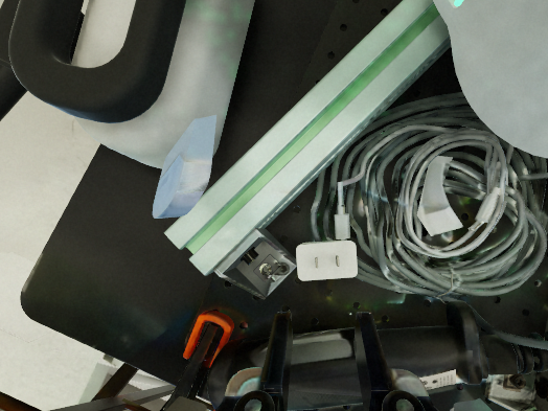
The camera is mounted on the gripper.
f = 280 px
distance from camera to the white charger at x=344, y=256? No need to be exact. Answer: 17 centimetres.
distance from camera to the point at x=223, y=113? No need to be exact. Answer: 22 centimetres.
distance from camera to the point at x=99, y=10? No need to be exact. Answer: 17 centimetres.
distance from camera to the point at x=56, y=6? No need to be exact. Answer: 16 centimetres.
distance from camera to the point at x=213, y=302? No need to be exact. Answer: 23 centimetres.
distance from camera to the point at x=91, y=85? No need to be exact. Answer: 14 centimetres.
